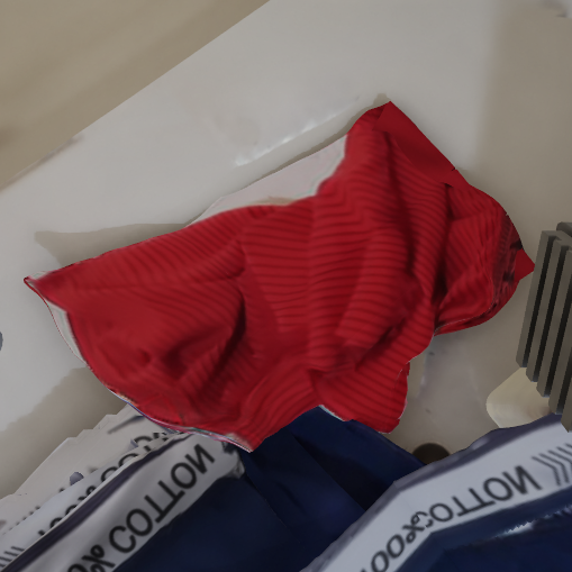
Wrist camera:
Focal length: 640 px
Could you estimate how far the red ribbed garment seen at (374,238) is from the camera in cm? No need to be exact. Tell me briefly.
Depth: 33 centimetres.
Could you estimate how far the point at (221,198) is from the camera in cm? No need to be exact. Tell me briefly.
Depth: 36 centimetres.
Could you estimate how far the point at (93,495) is from the camera in cm? No need to be exact. Tell me briefly.
Depth: 29 centimetres.
